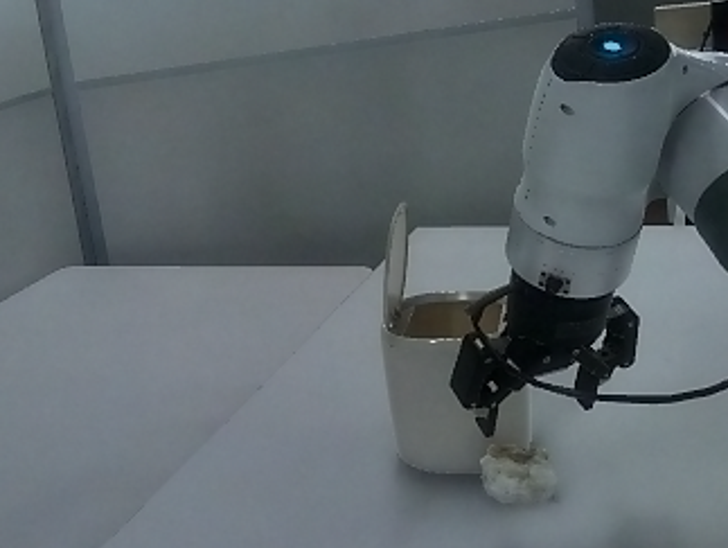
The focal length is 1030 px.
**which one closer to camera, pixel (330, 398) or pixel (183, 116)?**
pixel (330, 398)

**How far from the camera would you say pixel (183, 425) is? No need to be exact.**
approximately 1.1 metres

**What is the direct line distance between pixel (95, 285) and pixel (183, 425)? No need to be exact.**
approximately 0.6 metres

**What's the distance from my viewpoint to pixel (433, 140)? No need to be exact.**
approximately 2.0 metres

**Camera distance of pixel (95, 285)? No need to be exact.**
approximately 1.7 metres

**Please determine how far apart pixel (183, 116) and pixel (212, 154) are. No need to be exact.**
approximately 0.1 metres

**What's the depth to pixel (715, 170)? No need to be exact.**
approximately 0.7 metres

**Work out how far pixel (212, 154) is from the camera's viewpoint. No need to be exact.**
approximately 1.9 metres

